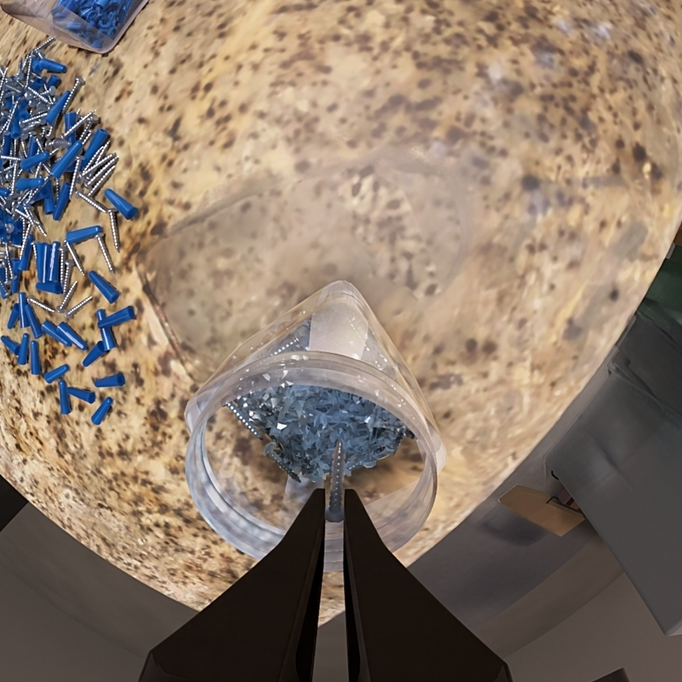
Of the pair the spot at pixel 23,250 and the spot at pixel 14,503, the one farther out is the spot at pixel 14,503.
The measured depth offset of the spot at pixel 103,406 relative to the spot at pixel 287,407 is 2.2 inches.
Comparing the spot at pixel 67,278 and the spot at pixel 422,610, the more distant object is the spot at pixel 67,278.
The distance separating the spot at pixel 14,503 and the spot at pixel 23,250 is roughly 23.0 inches.
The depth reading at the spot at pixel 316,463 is 7.0 inches.
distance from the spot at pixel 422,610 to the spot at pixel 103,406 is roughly 10.0 inches
